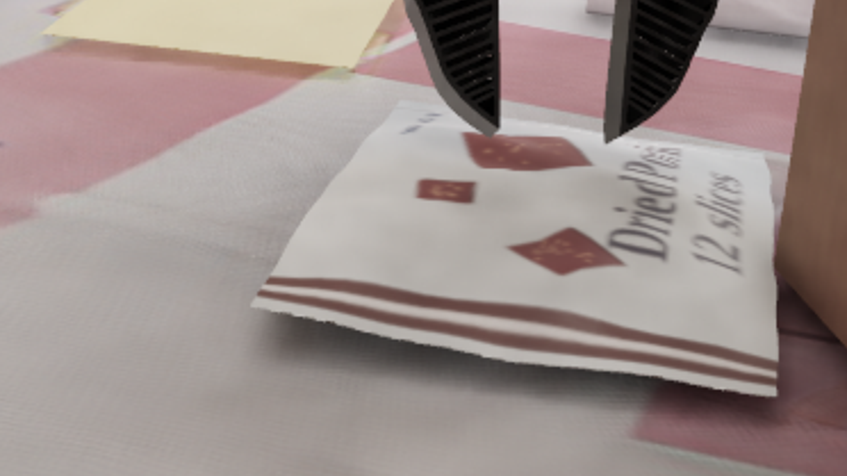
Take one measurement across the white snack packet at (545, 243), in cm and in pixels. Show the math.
Physical size ≈ 12.4 cm
Endpoints: (312, 209), (776, 278)
Apparent size = √((776 − 312)² + (278 − 209)²) = 469 px
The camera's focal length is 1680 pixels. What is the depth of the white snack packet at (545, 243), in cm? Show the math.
Distance from the camera = focal length × physical size ÷ apparent size = 1680 × 12.4 ÷ 469 = 44.4 cm
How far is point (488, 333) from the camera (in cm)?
39.2
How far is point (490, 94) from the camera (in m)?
0.431
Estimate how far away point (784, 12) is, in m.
0.703
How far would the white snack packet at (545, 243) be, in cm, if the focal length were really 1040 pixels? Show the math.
Distance from the camera = focal length × physical size ÷ apparent size = 1040 × 12.4 ÷ 469 = 27.5 cm
